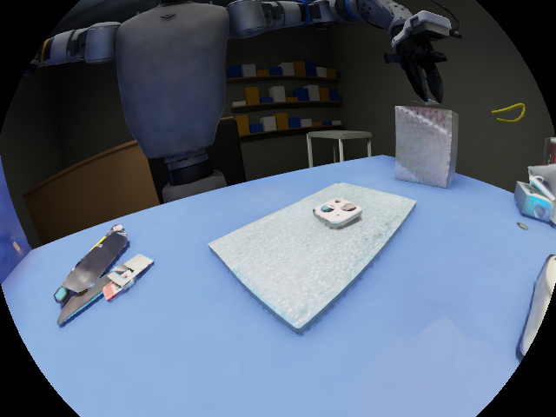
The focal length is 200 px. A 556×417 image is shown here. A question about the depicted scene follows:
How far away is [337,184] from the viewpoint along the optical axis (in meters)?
0.235

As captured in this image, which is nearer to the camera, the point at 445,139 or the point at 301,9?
the point at 445,139

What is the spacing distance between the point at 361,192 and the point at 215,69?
0.949 feet

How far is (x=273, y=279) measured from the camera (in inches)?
4.10

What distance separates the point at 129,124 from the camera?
0.248 meters

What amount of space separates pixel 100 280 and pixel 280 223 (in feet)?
0.539

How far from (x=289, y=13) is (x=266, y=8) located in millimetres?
47

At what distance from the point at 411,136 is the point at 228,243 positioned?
255 millimetres

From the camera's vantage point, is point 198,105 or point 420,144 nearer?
point 420,144

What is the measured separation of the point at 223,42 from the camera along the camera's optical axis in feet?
0.784

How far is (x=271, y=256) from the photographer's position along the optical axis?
0.123 metres

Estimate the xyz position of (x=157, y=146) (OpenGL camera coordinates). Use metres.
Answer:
(-0.203, 0.105, -0.281)

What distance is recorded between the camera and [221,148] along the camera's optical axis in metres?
0.833

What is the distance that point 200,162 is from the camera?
0.347 metres

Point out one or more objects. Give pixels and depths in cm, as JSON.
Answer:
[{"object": "small box", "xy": [431, 140], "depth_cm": 19.2}, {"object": "light grey sheet", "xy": [298, 259], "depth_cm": 11.8}, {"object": "dark blade", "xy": [107, 250], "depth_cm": 13.9}]

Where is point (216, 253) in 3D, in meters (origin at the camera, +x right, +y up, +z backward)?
(-0.043, -0.031, -0.132)

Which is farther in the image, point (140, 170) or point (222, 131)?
point (140, 170)

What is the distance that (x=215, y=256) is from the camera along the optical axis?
0.138 m
